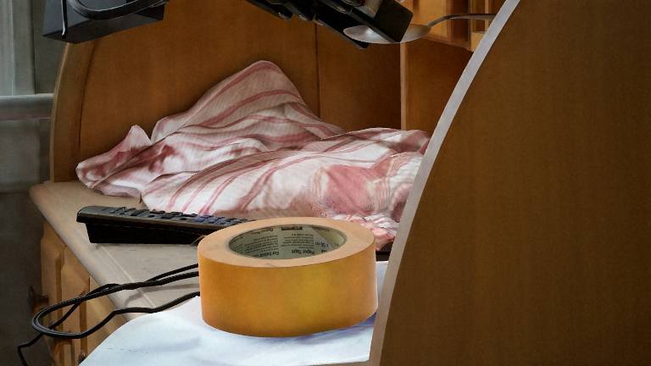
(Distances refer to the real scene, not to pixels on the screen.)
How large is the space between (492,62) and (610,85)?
0.191 ft

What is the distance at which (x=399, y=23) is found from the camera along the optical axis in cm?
123.9

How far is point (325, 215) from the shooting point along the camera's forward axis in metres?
1.769

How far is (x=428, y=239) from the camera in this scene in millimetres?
924

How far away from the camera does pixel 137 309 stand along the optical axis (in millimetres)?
1412

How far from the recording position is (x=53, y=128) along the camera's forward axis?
2091 mm

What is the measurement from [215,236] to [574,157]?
48.4 centimetres

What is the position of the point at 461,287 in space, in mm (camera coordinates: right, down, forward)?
(62, 47, 931)

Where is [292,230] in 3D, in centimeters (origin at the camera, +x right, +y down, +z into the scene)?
(-2.2, 3.2, 139.8)

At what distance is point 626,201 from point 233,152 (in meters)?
1.082

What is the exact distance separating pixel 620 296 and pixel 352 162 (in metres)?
0.913

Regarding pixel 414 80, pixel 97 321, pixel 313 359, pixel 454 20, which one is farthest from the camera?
pixel 414 80

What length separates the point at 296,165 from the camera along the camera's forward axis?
1.802 m

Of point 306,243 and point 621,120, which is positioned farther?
point 306,243

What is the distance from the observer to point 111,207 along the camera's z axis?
1.740 metres

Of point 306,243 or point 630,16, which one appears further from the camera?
point 306,243

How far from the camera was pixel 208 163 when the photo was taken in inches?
79.03
